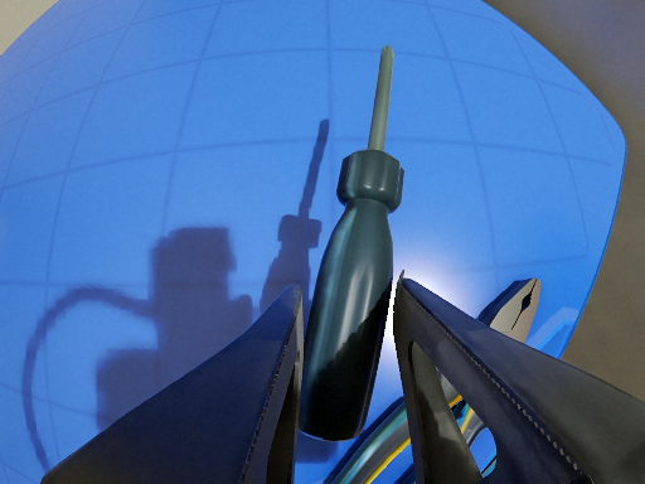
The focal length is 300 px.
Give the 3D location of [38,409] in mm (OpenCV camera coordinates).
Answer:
(-217, 127, 131)

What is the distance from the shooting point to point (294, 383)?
0.218ft

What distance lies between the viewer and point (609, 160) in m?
0.20

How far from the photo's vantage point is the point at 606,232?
0.18 metres

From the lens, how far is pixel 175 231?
168 mm

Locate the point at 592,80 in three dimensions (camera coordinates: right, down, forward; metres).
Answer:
(0.359, -0.215, 0.244)

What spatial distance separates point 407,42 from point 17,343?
41.0 centimetres

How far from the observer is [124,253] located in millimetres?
163

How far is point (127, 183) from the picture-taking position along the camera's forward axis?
0.17m

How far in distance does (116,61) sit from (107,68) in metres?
0.01

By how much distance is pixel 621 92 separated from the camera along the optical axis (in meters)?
0.22

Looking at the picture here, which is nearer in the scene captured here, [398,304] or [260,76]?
[398,304]

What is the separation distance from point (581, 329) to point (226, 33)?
947 mm

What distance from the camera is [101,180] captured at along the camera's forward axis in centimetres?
17.4

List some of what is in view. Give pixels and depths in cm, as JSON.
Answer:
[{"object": "screwdriver", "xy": [333, 352], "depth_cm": 7.6}]

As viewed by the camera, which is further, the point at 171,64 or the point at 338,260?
the point at 171,64

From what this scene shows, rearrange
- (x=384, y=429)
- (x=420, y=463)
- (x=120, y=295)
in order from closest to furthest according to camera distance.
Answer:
(x=420, y=463), (x=384, y=429), (x=120, y=295)

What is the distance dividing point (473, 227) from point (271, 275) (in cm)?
12.8
